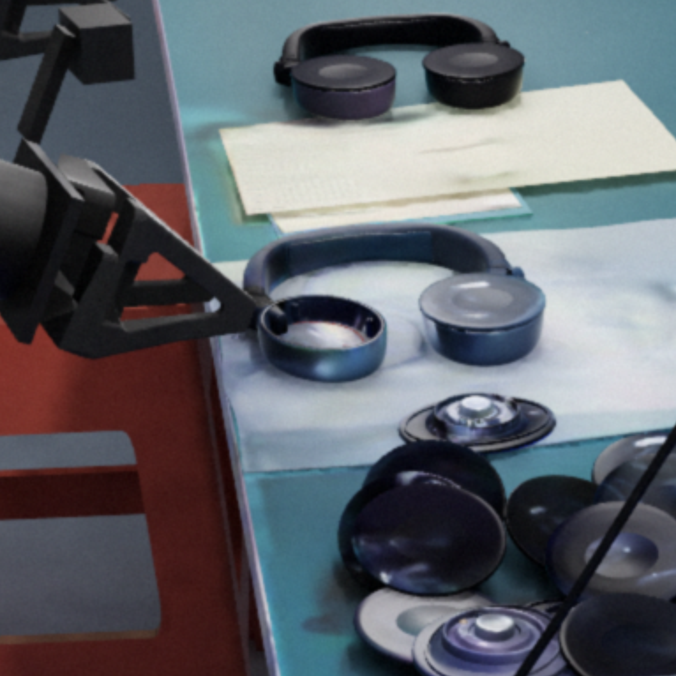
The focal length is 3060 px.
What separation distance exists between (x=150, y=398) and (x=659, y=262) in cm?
69.5

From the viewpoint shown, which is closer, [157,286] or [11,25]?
[157,286]

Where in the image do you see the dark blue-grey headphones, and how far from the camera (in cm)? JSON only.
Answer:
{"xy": [479, 304], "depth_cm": 165.8}

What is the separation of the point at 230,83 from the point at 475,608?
33.23 inches

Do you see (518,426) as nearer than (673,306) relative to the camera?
Yes

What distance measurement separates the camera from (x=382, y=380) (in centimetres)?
162.4

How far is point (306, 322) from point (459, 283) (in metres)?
0.09

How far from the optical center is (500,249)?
1734mm

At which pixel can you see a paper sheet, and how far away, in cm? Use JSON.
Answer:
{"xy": [373, 150], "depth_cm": 196.4}

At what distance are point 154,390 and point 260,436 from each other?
815mm

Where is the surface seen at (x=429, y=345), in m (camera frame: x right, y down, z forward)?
(0.050, 0.004, 1.660)

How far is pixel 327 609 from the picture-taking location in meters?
1.39

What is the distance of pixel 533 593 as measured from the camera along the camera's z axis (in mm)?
1394

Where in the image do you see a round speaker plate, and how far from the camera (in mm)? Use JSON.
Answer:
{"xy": [491, 415], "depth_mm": 1554}

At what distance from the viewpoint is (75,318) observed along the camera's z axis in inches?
50.12

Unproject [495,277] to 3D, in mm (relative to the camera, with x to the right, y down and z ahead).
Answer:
(87, -33, 1691)

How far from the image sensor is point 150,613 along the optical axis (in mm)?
2870

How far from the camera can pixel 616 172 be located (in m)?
1.90

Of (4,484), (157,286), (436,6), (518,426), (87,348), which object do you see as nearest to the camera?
(87,348)

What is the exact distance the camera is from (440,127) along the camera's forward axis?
6.586 ft

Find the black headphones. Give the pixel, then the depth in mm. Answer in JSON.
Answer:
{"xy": [496, 75], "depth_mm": 2026}
